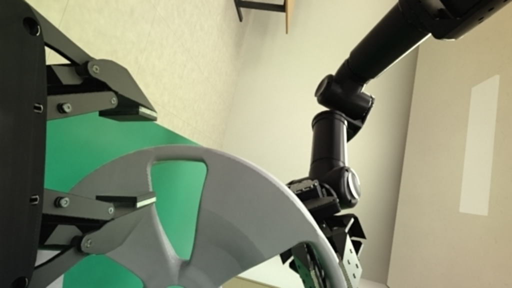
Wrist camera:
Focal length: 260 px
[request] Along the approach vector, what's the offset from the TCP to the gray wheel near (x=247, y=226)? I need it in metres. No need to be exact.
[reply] 0.06
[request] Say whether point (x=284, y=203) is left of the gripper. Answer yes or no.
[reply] no
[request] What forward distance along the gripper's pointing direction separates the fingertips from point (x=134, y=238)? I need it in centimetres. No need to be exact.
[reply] 6
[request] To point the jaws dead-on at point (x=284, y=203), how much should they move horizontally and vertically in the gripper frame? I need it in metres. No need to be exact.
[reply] 0.09 right / 0.04 down
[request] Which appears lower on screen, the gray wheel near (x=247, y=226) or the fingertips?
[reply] the gray wheel near (x=247, y=226)
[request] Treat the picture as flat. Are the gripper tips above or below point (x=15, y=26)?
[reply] below
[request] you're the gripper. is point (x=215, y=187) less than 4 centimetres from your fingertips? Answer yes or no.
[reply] no
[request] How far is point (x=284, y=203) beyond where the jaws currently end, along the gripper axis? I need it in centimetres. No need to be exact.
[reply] 5
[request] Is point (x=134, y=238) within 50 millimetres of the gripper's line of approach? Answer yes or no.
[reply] no
